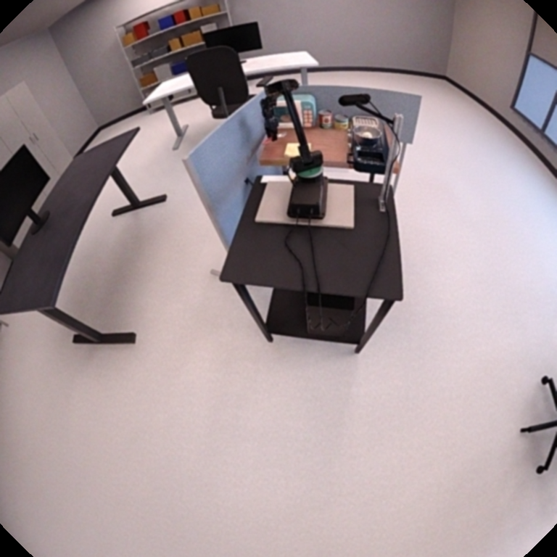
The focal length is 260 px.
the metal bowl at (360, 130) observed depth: 0.9 m
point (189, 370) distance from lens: 1.3 m
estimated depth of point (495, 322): 1.2 m
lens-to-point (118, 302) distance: 1.6 m
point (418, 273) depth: 1.4 m
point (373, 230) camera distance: 0.8 m
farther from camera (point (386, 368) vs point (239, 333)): Point (239, 333)
